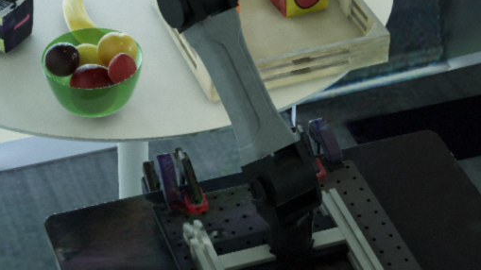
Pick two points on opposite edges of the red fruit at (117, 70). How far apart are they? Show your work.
True span ≈ 4.3 cm
Opposite edges: (110, 78), (131, 57)
Span in pixels = √((131 − 110)² + (78 − 57)²) = 30 px
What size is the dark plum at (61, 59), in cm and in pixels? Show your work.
True span ≈ 5.2 cm
Opposite edges: (44, 59), (80, 59)
Span in pixels = 80 − 44 = 36 px
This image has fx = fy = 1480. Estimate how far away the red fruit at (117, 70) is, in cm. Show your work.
Depth = focal length × true span / span in pixels = 1480 × 4.3 / 30 = 212.1 cm
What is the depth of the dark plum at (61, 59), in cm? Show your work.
Depth = focal length × true span / span in pixels = 1480 × 5.2 / 36 = 213.8 cm
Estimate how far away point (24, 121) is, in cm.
220.3
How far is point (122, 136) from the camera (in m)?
2.183
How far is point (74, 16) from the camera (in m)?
2.359
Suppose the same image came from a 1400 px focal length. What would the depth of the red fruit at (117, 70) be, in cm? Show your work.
Depth = focal length × true span / span in pixels = 1400 × 4.3 / 30 = 200.7 cm
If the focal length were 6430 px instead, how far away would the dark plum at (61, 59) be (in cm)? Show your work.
Depth = focal length × true span / span in pixels = 6430 × 5.2 / 36 = 928.8 cm
